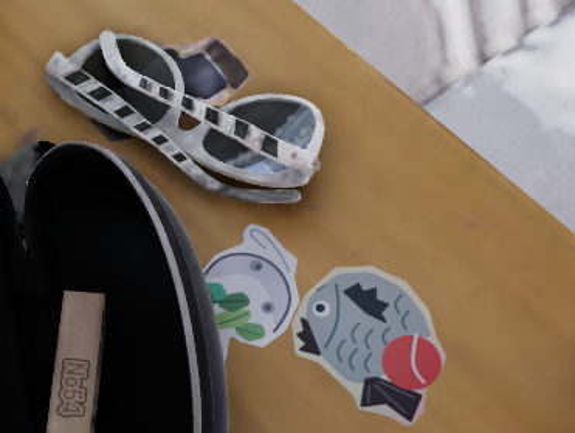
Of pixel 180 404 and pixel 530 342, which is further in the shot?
pixel 530 342

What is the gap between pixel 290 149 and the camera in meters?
0.441

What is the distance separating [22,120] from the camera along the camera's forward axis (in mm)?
479

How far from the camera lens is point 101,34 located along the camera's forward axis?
486 millimetres

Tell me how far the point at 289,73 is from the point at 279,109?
0.029 meters

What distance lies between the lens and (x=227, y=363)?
0.434 metres

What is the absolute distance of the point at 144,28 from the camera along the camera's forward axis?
503 millimetres

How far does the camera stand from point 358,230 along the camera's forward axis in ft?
1.519

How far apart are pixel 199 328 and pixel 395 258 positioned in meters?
0.112

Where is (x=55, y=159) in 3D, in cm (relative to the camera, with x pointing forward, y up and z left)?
(43.6, 2.2, 8.8)

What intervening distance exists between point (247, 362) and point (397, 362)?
0.182 ft

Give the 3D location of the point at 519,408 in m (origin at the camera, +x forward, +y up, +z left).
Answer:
(0.433, -0.070, -0.084)

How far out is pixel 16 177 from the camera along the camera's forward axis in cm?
45.3

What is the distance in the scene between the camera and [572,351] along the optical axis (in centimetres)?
44.4

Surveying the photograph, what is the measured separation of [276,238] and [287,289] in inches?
0.88
